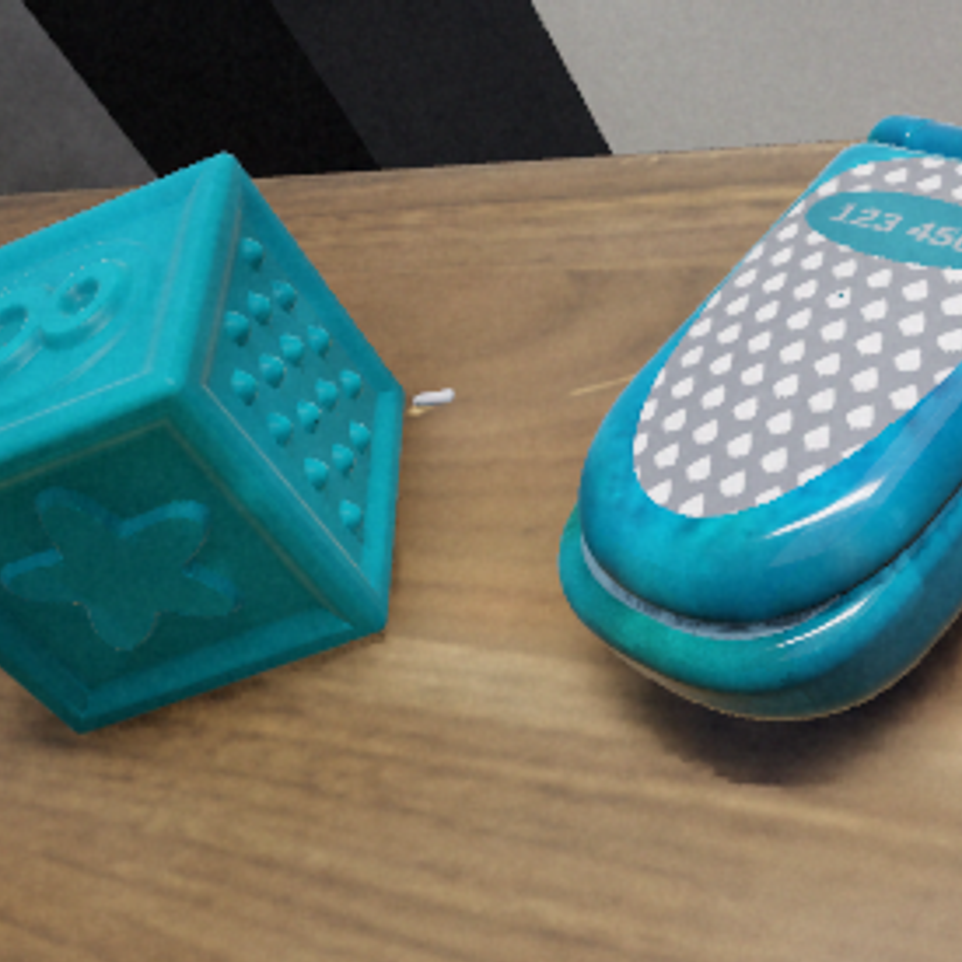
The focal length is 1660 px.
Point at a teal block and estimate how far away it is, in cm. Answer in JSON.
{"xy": [225, 446], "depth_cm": 21.6}
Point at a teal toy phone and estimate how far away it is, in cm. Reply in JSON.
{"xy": [767, 439], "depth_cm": 19.2}
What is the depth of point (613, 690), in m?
0.22
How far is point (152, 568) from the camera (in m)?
0.23
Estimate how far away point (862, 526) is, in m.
0.18
